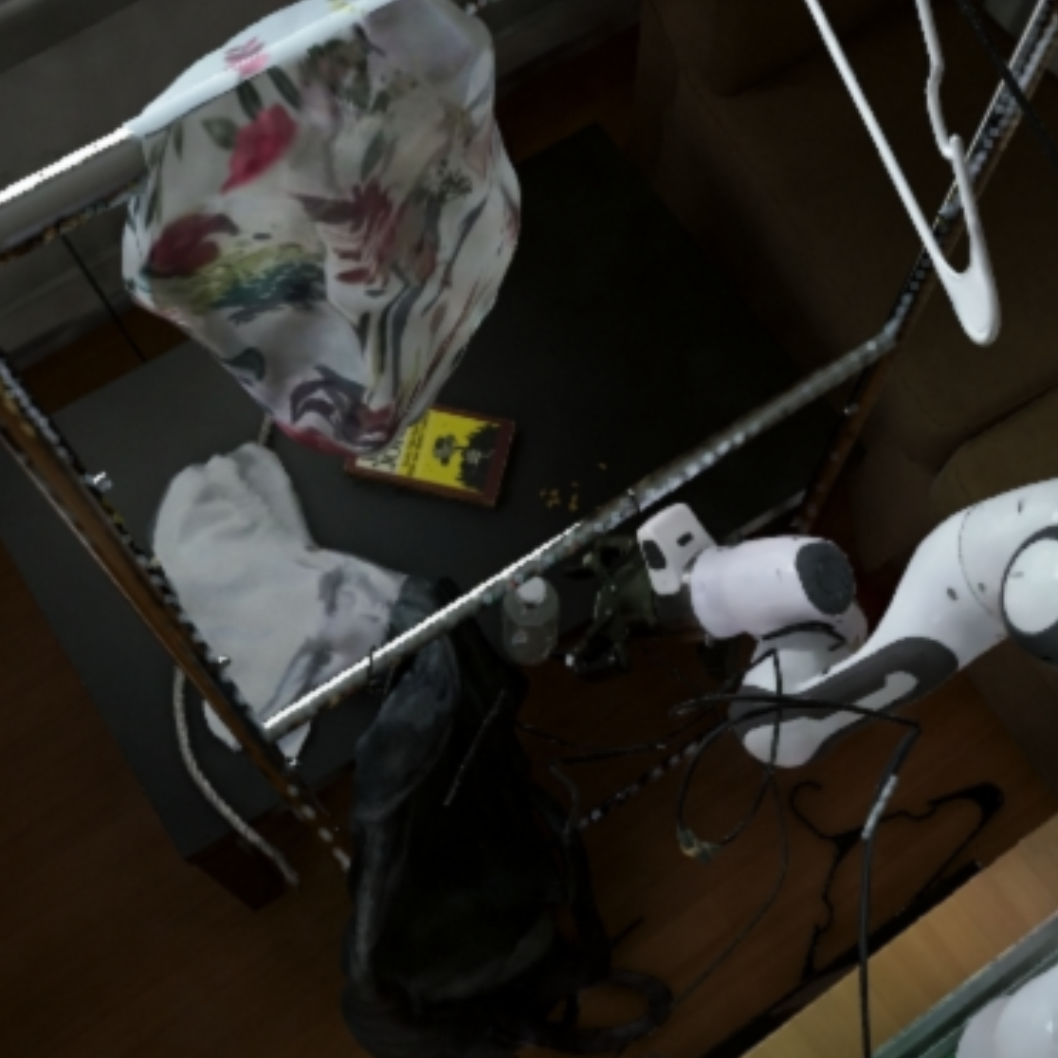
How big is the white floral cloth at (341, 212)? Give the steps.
Real size ≈ 17.6 cm
Edge pixels: (196, 340), (494, 79)
Size in pixels = √((494 − 196)² + (340 − 79)²) = 396 px
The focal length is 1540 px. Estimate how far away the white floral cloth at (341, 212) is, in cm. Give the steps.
Depth = focal length × real size ÷ size in pixels = 1540 × 17.6 ÷ 396 = 68.4 cm
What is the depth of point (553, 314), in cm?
190.4
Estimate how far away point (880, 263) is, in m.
1.927
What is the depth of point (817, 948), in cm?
213.1
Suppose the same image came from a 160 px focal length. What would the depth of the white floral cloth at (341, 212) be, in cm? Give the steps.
Depth = focal length × real size ÷ size in pixels = 160 × 17.6 ÷ 396 = 7.1 cm
